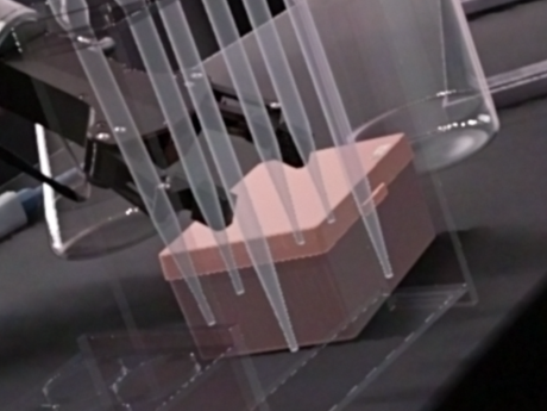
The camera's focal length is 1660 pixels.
What distance separates the spot at (406, 410) from the camera, in centimetres? Approximately 63.9 cm
What distance separates the spot at (507, 261) from the camera, in centimetres? Approximately 75.2 cm
What distance separates the spot at (308, 110) from the camera, in centimetres? Approximately 116.3 cm
What distance separates the spot at (527, 274) from the camera, in centimetres? Approximately 72.8 cm
What distance separates the spot at (284, 14) from the camera, in centimetres? Approximately 156.4 cm
What distance separates the spot at (174, 169) from the camera, in centimetres? Approximately 113.3 cm
